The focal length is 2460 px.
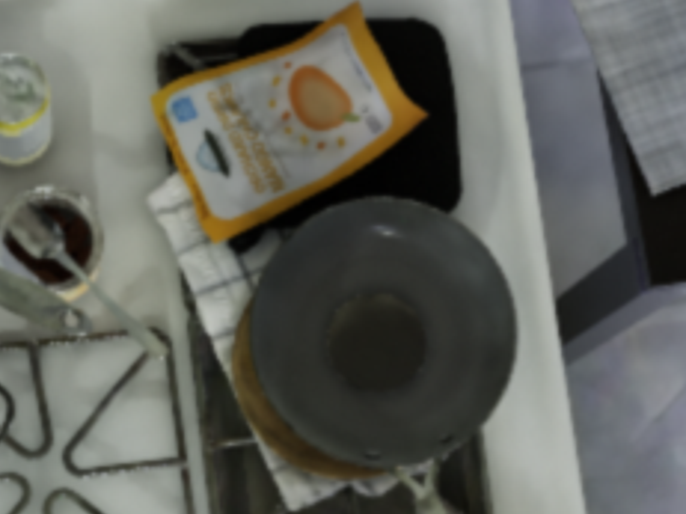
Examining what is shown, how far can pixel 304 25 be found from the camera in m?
1.96

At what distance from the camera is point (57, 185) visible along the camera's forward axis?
1.97 metres

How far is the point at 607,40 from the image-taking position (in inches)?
86.60

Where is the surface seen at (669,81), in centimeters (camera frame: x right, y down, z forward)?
(29.0, -15.6, 219.9)

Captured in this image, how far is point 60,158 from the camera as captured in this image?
1.97m

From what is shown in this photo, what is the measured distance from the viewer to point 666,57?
2.20 m

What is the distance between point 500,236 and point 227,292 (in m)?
0.23

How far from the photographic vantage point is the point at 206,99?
76.46 inches

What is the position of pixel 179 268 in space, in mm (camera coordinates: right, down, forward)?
(-130, 10, 1963)

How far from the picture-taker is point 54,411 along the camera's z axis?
6.354ft

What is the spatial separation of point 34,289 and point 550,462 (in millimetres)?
442

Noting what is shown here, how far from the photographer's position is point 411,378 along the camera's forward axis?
6.264 feet

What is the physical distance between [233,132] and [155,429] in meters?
0.24

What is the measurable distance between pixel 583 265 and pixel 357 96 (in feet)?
3.52
